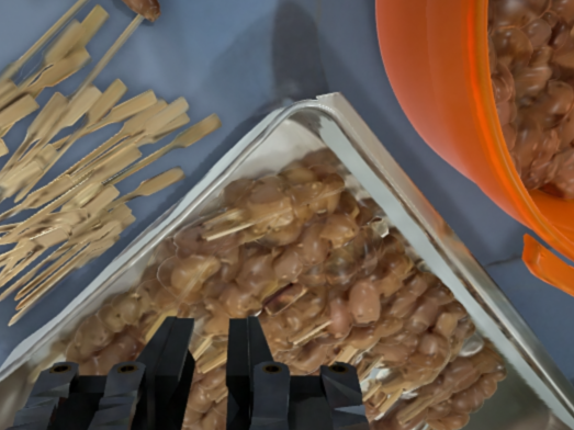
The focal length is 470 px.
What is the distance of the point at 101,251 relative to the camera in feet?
1.051

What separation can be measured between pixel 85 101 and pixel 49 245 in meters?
0.092

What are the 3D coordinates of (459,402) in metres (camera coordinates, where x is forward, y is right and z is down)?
(0.419, 0.144, 0.158)

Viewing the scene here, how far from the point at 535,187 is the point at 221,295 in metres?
0.223

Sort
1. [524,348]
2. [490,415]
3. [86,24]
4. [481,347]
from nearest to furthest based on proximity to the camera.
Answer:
[86,24] → [524,348] → [481,347] → [490,415]

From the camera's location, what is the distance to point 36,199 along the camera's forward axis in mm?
293

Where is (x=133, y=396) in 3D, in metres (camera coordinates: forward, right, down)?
(0.122, -0.041, 0.048)

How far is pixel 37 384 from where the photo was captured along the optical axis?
0.127 meters

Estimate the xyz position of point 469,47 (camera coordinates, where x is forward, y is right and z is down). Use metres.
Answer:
(0.178, 0.065, -0.061)

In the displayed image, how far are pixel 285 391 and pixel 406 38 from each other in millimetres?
196

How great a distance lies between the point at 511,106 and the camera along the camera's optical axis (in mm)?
292

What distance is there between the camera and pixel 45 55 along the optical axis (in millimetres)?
267

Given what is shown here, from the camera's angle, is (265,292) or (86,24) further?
(265,292)

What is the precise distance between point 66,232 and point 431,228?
225 millimetres

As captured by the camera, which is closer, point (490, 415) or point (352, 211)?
point (352, 211)

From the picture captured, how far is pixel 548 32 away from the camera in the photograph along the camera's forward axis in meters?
0.284

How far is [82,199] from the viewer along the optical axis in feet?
0.991

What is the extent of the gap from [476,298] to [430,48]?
18.2cm

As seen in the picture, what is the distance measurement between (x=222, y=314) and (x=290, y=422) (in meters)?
0.191

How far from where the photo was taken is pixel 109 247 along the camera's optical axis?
0.320 meters

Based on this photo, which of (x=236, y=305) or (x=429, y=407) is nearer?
(x=236, y=305)

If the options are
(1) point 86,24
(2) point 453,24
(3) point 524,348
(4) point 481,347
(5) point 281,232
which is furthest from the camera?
(4) point 481,347

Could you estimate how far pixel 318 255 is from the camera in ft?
1.061
